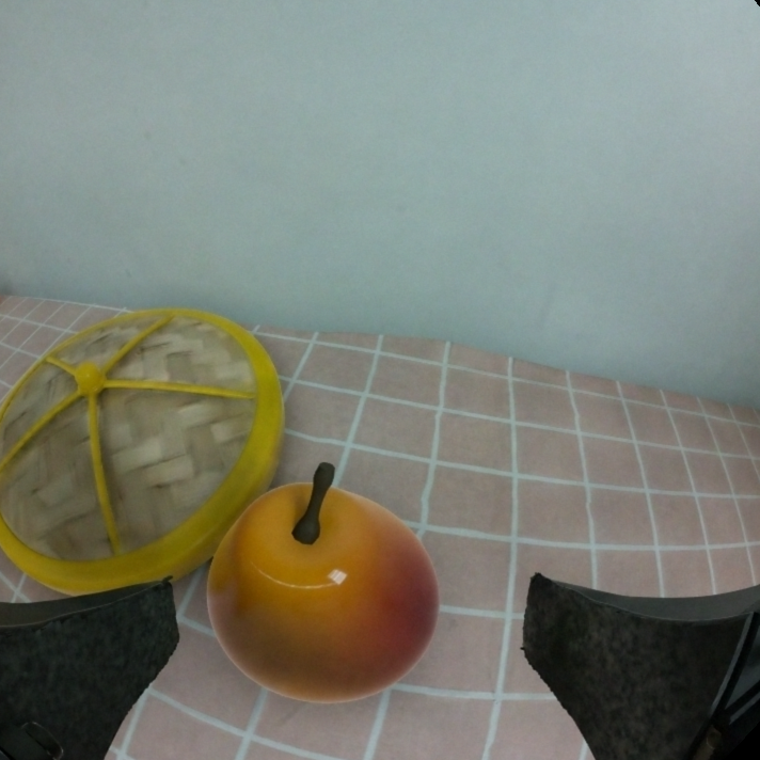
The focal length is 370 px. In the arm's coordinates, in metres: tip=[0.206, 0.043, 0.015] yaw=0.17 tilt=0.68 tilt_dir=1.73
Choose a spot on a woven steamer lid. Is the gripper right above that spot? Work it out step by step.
Woven steamer lid: pixel (158, 489)
Where the gripper would land: (347, 644)
Offset right in the image ≈ -0.089 m
Offset up in the image ≈ 0.060 m
Image right, in the arm's axes = (cos(yaw), sin(yaw)) = (cos(0.17), sin(0.17)) = (0.986, 0.169)
Image up, in the arm's axes = (-sin(yaw), cos(yaw)) = (-0.169, 0.986)
Move = offset right · image right + offset up · image up = -0.089 · (0.986, 0.169) + 0.060 · (-0.169, 0.986) = (-0.098, 0.044) m
Goal = tip + move = (0.206, 0.043) + (-0.098, 0.044) = (0.108, 0.087) m
Distance to move = √((-0.098)² + 0.044²) = 0.107 m
Lined up (within 0.02 m)? 0.107 ≥ 0.02, so no
